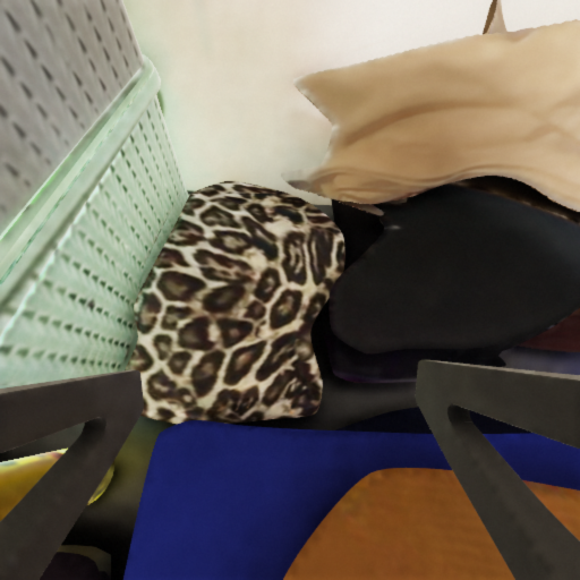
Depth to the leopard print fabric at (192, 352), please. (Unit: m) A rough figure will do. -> It's about 0.16 meters away.
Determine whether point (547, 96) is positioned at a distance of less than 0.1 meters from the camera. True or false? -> false
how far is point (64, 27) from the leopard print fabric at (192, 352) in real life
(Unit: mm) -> roughly 187 millimeters
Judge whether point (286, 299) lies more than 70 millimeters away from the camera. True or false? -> true
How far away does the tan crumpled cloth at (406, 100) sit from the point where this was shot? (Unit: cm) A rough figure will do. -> The camera is 15 centimeters from the tan crumpled cloth at (406, 100).
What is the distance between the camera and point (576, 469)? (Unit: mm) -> The camera is 116 millimeters from point (576, 469).
